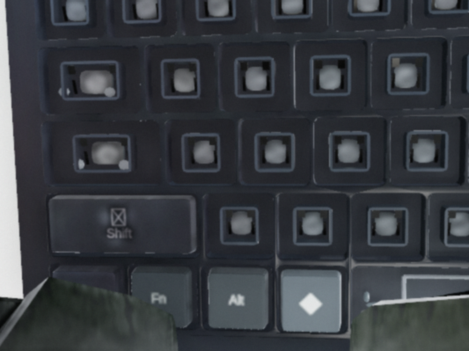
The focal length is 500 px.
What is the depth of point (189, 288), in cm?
13.3
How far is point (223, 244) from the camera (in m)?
0.137
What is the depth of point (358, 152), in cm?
13.0
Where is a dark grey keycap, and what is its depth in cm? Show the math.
Location: (226, 300)
Opposite edges: (238, 267), (238, 328)
Size in the image = 328 − 267 = 61 px
Real size ≈ 1.6 cm
Depth = focal length × real size / size in the image = 500 × 1.6 / 61 = 13.1 cm
